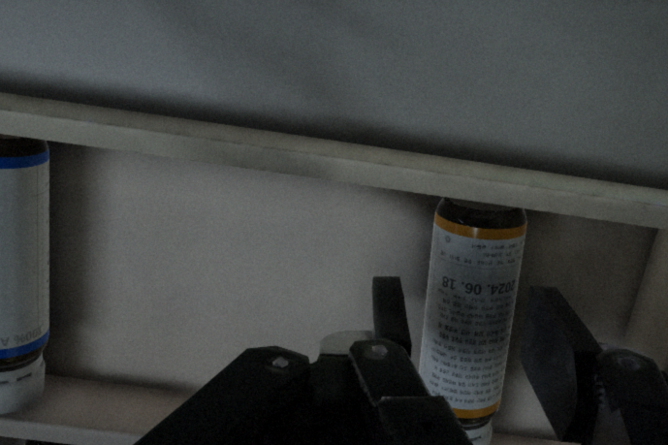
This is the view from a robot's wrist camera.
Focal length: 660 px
Would lining up on the surface at [365, 299] mean heading right? No.
Would lining up on the surface at [235, 131] mean heading right? No.
Would lining up on the surface at [110, 406] mean heading right? No.
What depth does the camera see the surface at [235, 131] at? Roughly is fine. Write numbers in words. Seven inches.
In the wrist cam view, is the surface at [235, 131] up or down from where the gripper points, and by how much? Roughly is fine. Write numbers in words. Up: two inches.
how far is the surface at [365, 299] in front of gripper along the direction its pointing
Roughly is fine. Write numbers in words. One inch.
